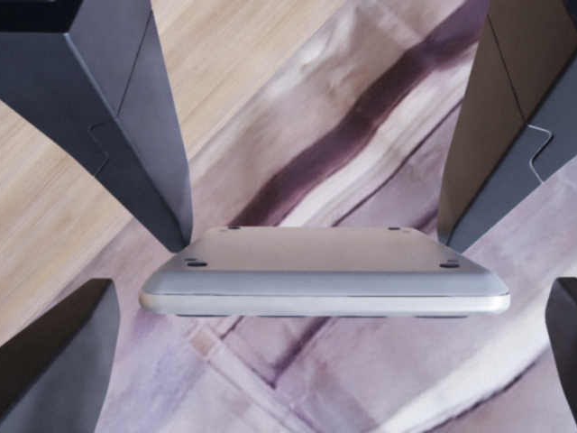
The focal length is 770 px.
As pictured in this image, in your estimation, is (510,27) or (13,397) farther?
(510,27)

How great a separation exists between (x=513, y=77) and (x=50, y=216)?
19.54 inches

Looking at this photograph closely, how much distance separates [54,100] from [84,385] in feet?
0.148

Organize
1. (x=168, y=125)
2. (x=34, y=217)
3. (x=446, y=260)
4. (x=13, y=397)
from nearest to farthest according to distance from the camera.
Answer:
(x=13, y=397), (x=446, y=260), (x=168, y=125), (x=34, y=217)

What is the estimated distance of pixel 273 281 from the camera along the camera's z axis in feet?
0.373

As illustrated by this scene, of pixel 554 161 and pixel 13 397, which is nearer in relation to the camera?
pixel 13 397

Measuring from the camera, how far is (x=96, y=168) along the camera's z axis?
138 mm

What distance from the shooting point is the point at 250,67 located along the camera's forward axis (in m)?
0.614

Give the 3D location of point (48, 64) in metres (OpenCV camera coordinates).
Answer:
(-0.035, -0.022, 0.112)

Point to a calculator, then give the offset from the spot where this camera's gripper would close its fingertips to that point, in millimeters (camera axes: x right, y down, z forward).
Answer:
[236,280], offset (-16, -4, -25)

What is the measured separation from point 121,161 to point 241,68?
48.0 cm

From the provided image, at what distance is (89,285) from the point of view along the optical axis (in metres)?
0.132

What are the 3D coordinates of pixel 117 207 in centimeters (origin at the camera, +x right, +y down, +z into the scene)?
(-14.3, -0.7, 64.2)

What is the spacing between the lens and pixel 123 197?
0.486 feet

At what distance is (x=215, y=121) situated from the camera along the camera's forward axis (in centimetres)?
64.4

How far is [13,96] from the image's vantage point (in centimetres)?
11.9

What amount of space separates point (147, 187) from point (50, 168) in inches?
15.97

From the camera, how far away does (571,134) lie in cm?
12.5
